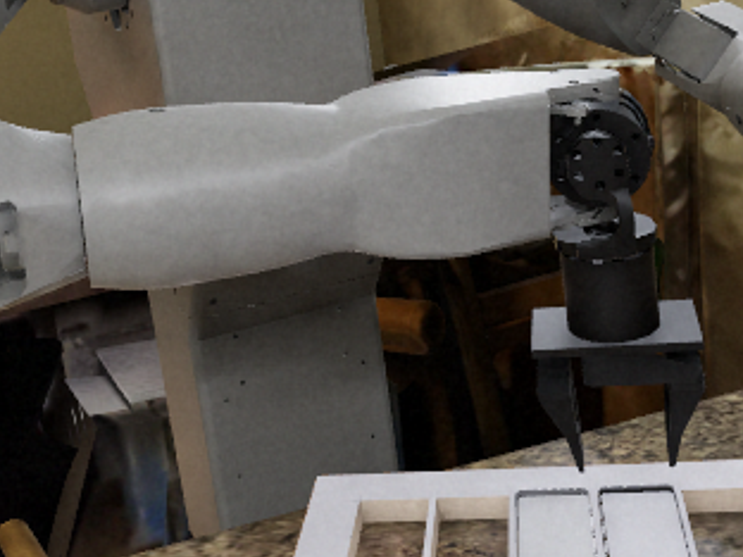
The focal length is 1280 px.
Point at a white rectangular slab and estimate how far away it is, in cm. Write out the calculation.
Position in the image: (544, 532)
Endpoints: (519, 532), (592, 532)
Apparent size = 592 - 519 = 73 px
True size ≈ 4.8 cm
Depth = focal length × true size / apparent size = 1280 × 4.8 / 73 = 84.2 cm
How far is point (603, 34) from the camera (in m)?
1.333
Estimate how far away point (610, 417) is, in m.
2.169
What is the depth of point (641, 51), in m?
1.382
